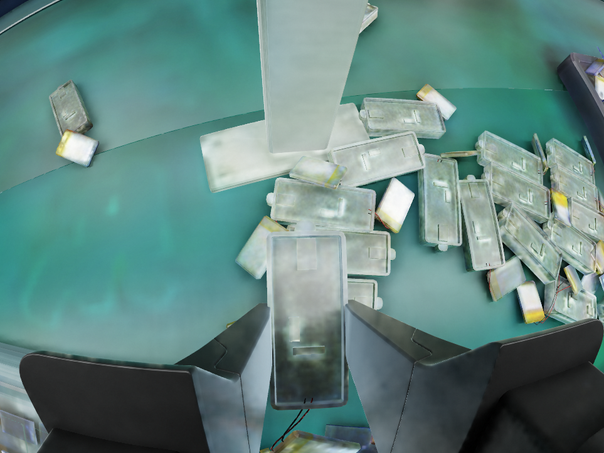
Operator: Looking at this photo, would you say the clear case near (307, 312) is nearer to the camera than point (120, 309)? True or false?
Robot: true
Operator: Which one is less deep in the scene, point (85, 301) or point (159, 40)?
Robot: Point (85, 301) is nearer the lens.
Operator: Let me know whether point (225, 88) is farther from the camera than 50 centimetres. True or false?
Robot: false
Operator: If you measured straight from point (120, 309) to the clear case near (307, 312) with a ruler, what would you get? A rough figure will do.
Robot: Estimated: 13 centimetres.
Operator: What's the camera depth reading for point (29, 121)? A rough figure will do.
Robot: Depth: 20 centimetres.
